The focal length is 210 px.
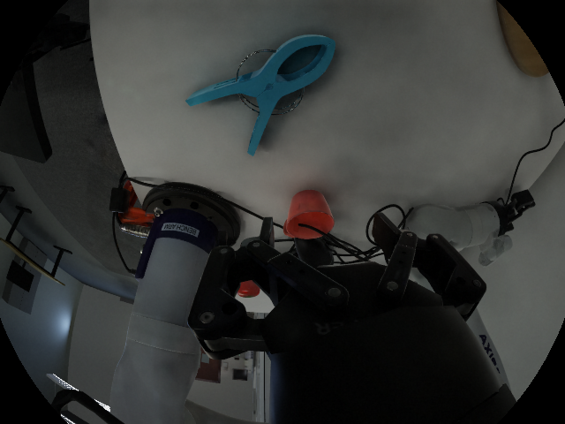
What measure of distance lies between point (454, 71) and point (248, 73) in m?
0.196

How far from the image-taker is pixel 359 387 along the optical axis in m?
0.028

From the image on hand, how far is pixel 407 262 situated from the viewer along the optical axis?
85 mm

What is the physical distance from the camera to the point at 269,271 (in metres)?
0.100

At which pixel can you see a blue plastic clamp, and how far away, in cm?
(260, 79), 12.9 cm

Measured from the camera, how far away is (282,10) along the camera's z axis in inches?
3.97

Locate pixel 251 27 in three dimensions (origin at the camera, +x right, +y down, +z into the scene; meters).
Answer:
(-0.024, -0.139, 0.112)

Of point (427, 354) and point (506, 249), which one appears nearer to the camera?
point (427, 354)

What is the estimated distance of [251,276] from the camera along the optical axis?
118 millimetres

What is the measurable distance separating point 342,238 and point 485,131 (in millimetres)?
288

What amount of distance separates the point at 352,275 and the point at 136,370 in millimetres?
220

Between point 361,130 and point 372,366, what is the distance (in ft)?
0.660

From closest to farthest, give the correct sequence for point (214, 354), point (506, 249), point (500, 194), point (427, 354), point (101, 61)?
point (427, 354), point (214, 354), point (101, 61), point (506, 249), point (500, 194)

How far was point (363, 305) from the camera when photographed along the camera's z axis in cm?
7.4

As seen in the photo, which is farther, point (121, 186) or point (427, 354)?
point (121, 186)

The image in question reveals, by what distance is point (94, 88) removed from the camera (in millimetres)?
637

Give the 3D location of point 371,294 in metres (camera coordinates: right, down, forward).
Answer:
(0.038, 0.035, 0.079)

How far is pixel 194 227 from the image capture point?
0.820 ft
